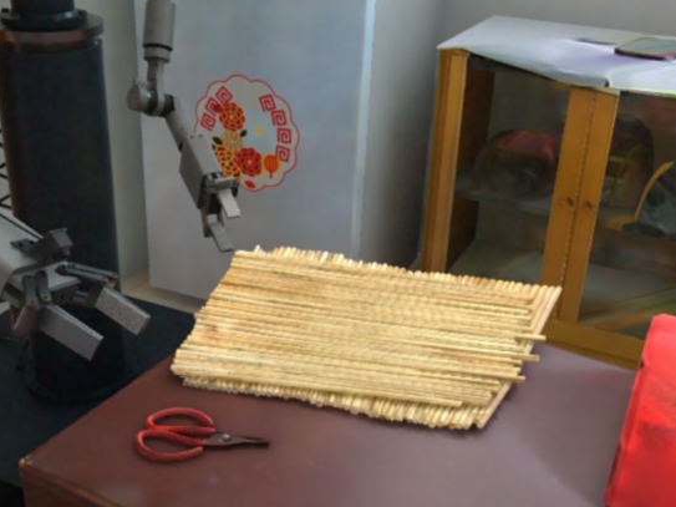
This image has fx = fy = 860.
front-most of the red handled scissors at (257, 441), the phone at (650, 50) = red handled scissors
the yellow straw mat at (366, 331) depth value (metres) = 1.24
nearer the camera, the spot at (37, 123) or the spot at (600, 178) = spot at (37, 123)
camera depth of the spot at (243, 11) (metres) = 1.82
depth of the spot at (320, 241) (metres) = 1.96
